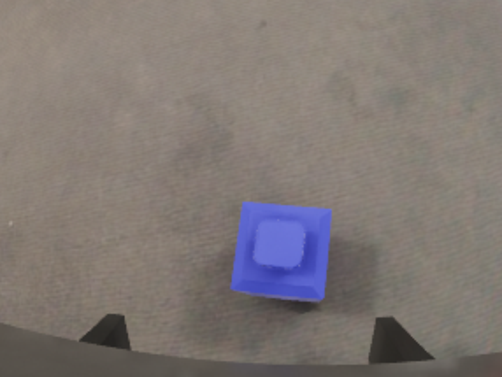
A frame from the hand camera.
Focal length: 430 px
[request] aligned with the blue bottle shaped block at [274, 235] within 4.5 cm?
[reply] yes
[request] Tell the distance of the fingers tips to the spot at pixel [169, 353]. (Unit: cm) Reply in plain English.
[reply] 14.8 cm away.
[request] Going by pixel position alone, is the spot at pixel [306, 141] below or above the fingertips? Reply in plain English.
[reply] The spot at pixel [306, 141] appears above the fingertips in the image.
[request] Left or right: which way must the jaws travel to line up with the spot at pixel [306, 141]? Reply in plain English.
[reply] Right, that's it.
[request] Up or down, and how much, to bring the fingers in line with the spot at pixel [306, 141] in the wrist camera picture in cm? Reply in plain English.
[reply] Offset is 3.5 cm up.
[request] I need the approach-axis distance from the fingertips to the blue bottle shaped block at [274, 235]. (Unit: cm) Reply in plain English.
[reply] That'd be 5.7 cm.
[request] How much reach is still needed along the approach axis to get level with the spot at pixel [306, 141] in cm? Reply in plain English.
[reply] Estimated 17.7 cm.
